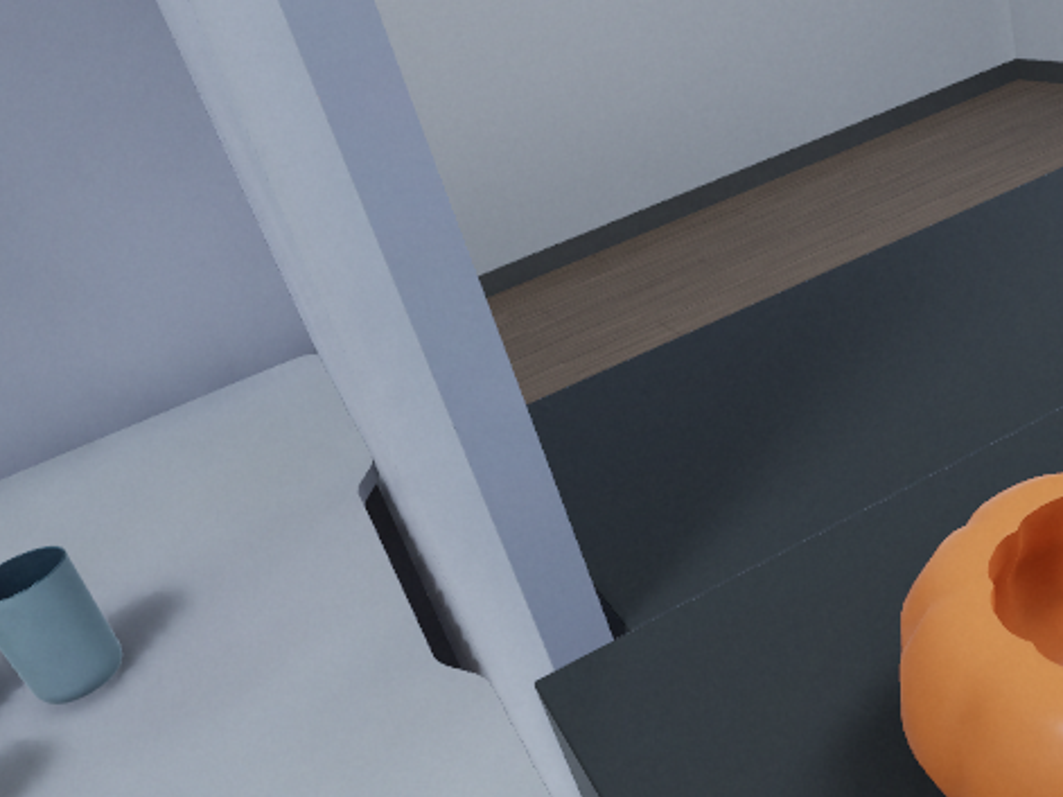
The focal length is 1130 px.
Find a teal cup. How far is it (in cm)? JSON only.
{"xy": [37, 617], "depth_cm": 80.9}
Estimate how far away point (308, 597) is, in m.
0.892
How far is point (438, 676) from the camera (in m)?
0.755
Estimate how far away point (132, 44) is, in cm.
123.4
